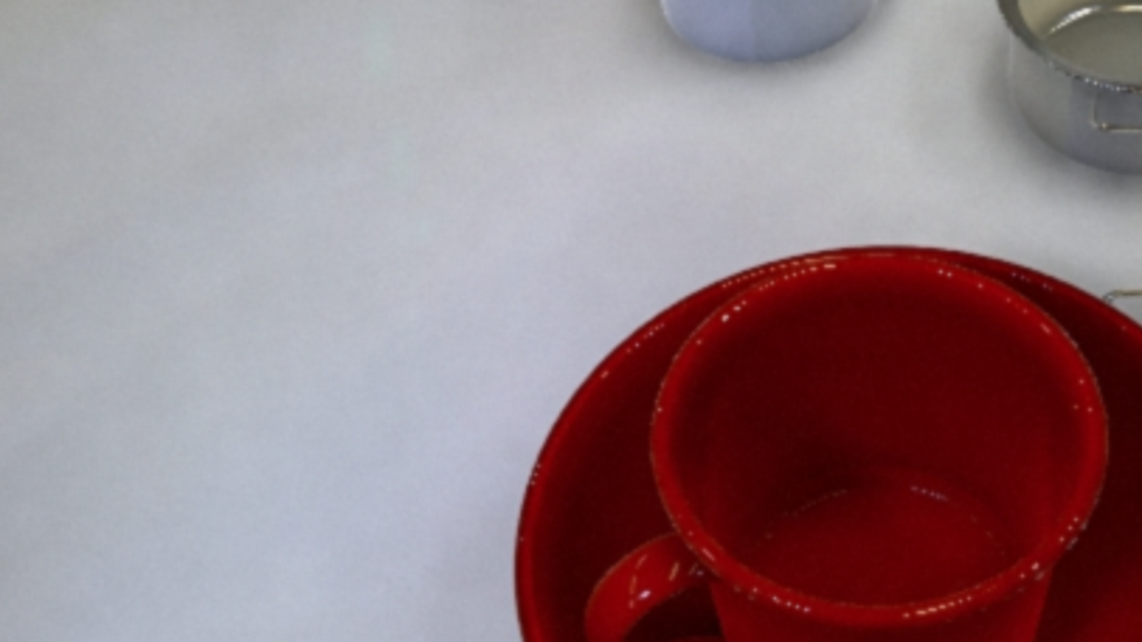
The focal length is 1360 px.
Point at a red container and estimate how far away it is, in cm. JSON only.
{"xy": [884, 429], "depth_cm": 34.3}
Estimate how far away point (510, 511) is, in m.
0.374
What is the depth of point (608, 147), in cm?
45.6
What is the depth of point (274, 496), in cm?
38.6
